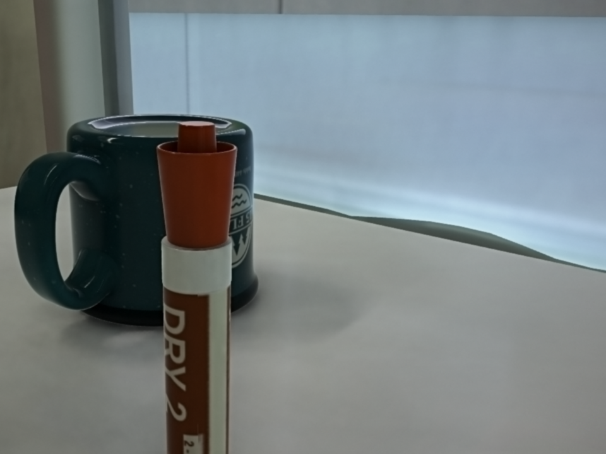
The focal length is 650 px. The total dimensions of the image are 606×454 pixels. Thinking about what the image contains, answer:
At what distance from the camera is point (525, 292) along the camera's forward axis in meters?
0.38

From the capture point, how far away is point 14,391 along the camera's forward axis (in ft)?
0.85

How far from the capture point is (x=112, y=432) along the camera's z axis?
23.4 cm

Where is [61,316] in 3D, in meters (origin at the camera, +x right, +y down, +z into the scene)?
(-0.122, 0.045, 0.326)

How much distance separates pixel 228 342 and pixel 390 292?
0.22m

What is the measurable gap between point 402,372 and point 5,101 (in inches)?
37.32

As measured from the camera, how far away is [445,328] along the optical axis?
0.33 m

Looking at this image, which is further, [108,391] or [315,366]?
[315,366]

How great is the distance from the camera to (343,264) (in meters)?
0.42

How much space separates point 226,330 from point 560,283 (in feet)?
0.96

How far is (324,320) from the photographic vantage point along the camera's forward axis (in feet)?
1.10

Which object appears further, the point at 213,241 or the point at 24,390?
the point at 24,390

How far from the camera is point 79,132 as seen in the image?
309 mm

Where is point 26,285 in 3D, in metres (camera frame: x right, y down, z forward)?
(-0.156, 0.033, 0.362)

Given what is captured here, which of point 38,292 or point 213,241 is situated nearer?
point 213,241

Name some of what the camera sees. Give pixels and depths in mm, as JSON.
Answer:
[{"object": "marker", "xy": [199, 386], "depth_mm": 162}]

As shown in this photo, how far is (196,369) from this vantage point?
0.16 meters

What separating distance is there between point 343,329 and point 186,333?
6.93 inches
